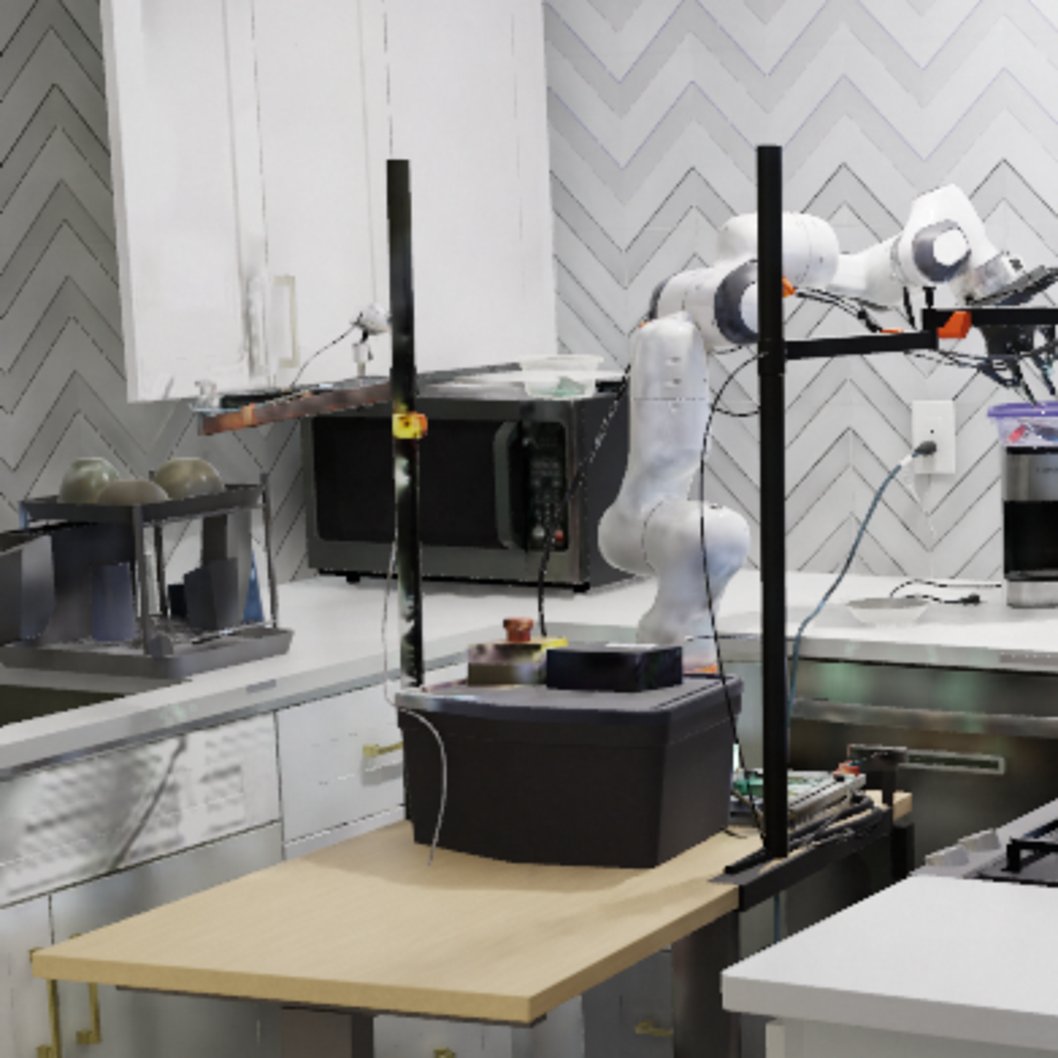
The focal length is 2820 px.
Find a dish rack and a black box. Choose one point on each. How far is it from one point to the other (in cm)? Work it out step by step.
Dish rack: pixel (33, 577), depth ≈ 390.2 cm
Black box: pixel (591, 658), depth ≈ 361.4 cm
Difference across the image ≈ 80.9 cm
Depth difference = 390.2 − 361.4 = 28.8 cm
Distance = √(difference across the image² + depth difference²) = √(80.9² + 28.8²) = 85.9 cm
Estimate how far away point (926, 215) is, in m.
4.146
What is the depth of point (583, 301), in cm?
504.6
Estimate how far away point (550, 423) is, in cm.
461.2
